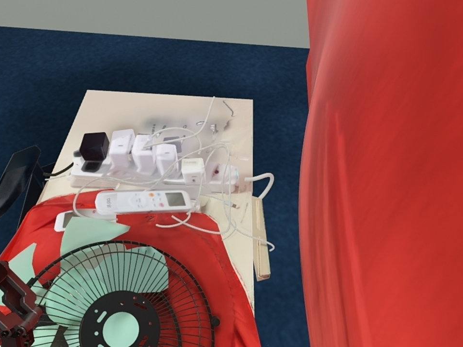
**Question:** Ignore everything else; how wide is the white remote at (134, 206)?
**Answer:** 4.2 cm.

**Question:** Please tell me the depth of the white cables at (120, 180) as seen from the camera.
**Answer:** 65.5 cm.

**Question:** Is the white remote at (134, 206) nearer the camera than the black fan grille at (85, 337), or is it the reverse?
**Answer:** The black fan grille.

